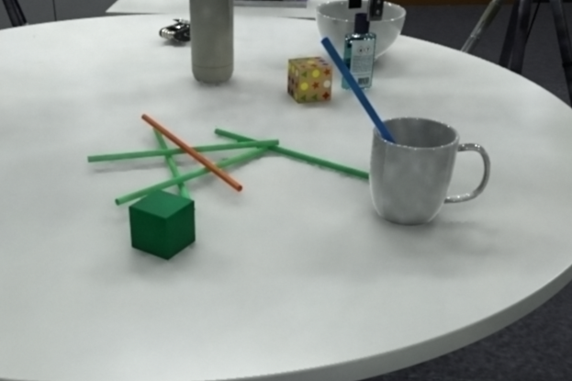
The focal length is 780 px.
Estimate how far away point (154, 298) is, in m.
0.734
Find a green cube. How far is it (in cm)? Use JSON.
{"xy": [160, 231], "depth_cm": 77.8}
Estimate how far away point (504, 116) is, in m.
1.131
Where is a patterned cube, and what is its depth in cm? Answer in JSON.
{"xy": [307, 84], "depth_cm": 116.6}
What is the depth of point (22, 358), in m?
0.659
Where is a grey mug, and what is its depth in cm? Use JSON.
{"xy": [409, 194], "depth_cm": 81.7}
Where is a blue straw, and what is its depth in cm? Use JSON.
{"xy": [371, 111], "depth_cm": 78.9}
